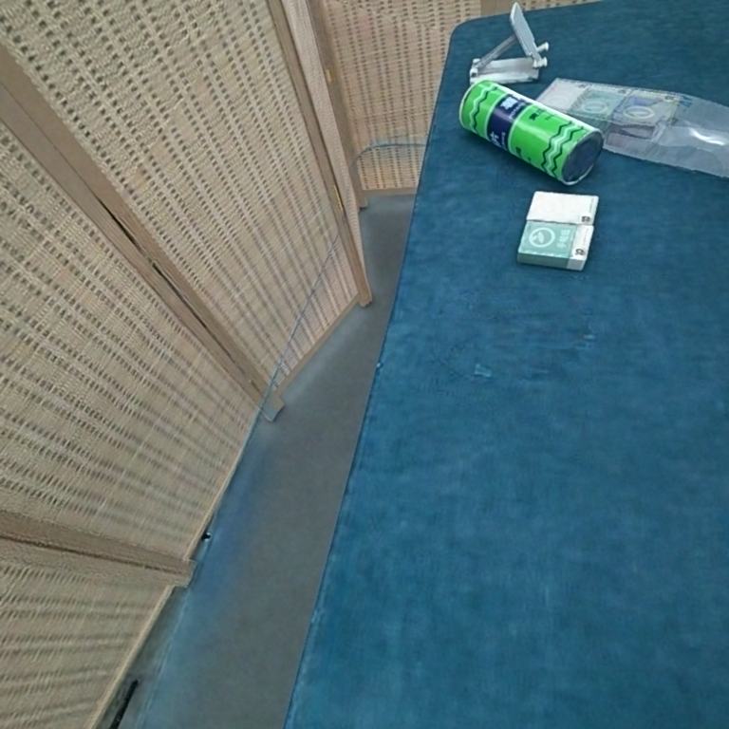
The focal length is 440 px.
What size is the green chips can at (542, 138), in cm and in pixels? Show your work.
Actual span ≈ 20.1 cm
Edges: (465, 104), (594, 162)
Span in pixels = √((594 − 465)² + (162 − 104)²) = 141 px
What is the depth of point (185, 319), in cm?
93.0
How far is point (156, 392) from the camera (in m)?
0.909
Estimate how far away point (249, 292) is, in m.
1.060
